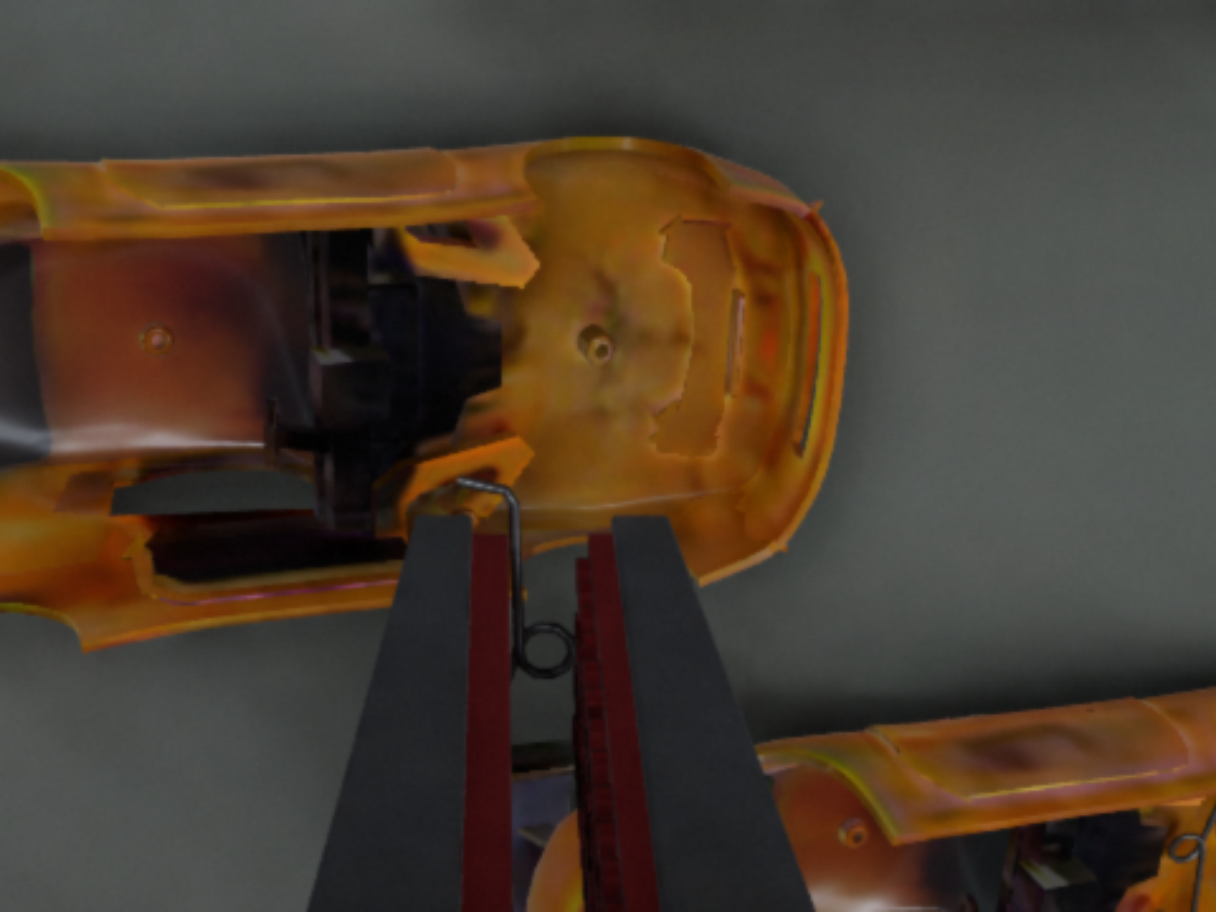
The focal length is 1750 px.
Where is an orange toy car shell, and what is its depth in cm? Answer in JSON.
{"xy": [62, 381], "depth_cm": 21.5}
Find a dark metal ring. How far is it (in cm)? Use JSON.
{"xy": [520, 642], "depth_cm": 14.8}
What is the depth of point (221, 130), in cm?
21.2
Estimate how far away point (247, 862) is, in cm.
25.8
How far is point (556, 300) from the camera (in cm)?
21.6
